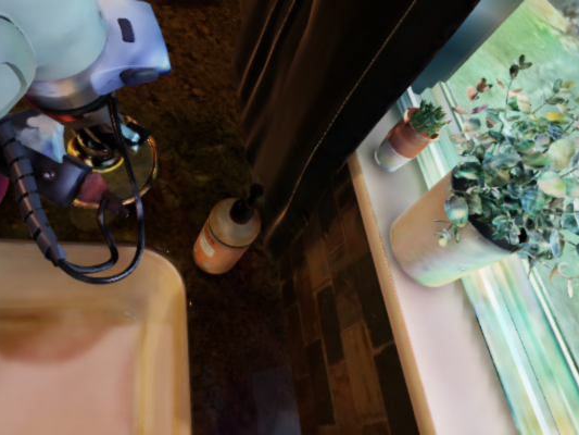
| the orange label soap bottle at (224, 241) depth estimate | 51 cm |
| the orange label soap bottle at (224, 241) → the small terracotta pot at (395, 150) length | 24 cm |
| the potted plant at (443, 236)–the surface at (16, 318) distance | 67 cm |
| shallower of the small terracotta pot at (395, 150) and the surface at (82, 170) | the surface at (82, 170) |
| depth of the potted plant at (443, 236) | 28 cm |
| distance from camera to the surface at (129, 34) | 33 cm |
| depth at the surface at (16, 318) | 65 cm |
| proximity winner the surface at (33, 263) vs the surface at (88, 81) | the surface at (88, 81) |
